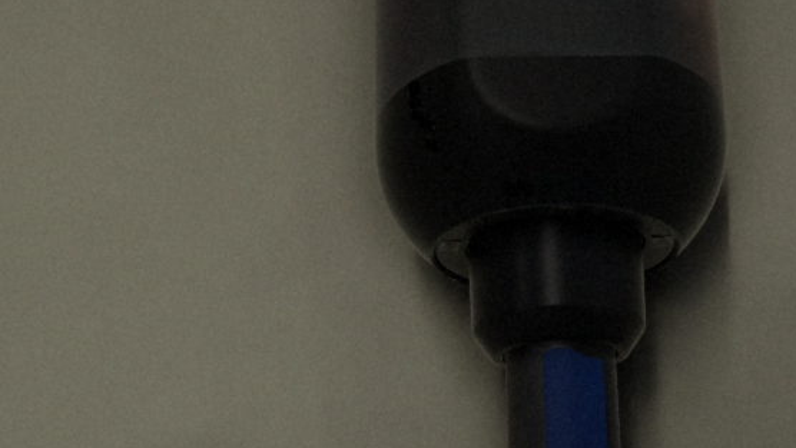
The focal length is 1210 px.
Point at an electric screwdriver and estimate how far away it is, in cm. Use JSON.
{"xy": [498, 130], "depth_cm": 10.1}
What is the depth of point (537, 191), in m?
0.103
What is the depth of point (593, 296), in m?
0.107
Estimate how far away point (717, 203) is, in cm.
13.5
